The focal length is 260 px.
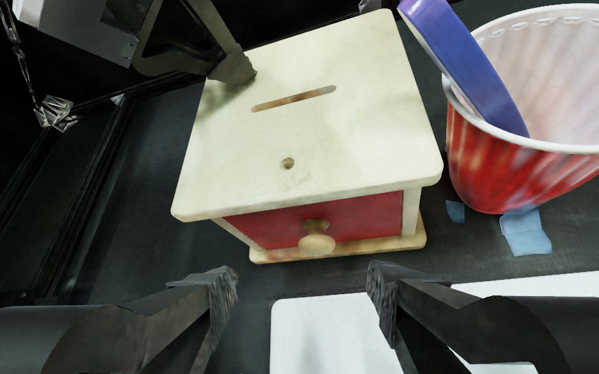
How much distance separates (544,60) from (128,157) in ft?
1.530

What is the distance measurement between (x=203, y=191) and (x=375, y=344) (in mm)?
154

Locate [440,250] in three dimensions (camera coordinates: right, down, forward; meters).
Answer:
(0.109, 0.050, 0.201)

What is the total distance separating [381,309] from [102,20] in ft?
0.426

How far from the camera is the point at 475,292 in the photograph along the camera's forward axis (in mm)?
176

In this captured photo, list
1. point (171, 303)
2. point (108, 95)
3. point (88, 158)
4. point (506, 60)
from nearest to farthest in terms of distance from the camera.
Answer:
point (171, 303), point (506, 60), point (88, 158), point (108, 95)

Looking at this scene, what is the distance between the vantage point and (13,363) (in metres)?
0.036

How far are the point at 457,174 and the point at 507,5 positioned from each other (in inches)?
11.04

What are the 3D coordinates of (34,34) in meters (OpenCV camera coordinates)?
(-0.385, -0.222, 0.393)

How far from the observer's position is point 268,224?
0.186 meters

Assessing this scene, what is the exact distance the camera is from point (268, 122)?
17.0 cm

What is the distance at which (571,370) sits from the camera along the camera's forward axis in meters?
0.034

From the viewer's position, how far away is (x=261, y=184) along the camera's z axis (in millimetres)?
146

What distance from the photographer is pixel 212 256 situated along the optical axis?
0.856 feet

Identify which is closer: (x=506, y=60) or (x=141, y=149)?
(x=506, y=60)

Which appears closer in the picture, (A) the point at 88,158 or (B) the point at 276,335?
(B) the point at 276,335

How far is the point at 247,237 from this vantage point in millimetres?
208
